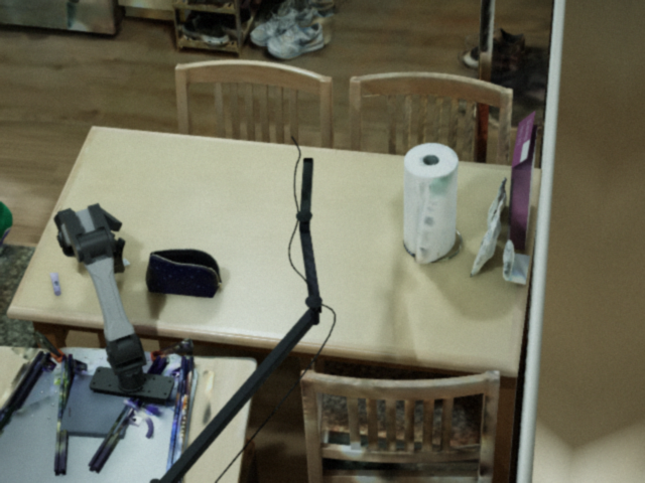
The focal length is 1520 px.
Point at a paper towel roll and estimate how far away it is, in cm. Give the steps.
Pixel: (436, 237)
Edge pixels: (431, 142), (431, 261)
Apparent span = 261 - 142 = 119 px
Physical span ~ 31.6 cm
Depth = focal length * physical span / apparent span = 1520 * 31.6 / 119 = 403.6 cm
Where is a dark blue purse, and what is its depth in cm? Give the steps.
Pixel: (181, 269)
Edge pixels: (147, 268), (220, 274)
Apparent span = sqrt((220 - 147)**2 + (274 - 268)**2) = 73 px
Physical span ~ 19.0 cm
Depth = focal length * physical span / apparent span = 1520 * 19.0 / 73 = 395.6 cm
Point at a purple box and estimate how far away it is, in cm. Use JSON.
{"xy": [516, 226], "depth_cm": 394.9}
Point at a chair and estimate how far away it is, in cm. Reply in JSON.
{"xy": [236, 69], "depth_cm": 446.1}
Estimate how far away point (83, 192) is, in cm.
422.6
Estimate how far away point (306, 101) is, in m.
5.706
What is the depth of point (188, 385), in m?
3.667
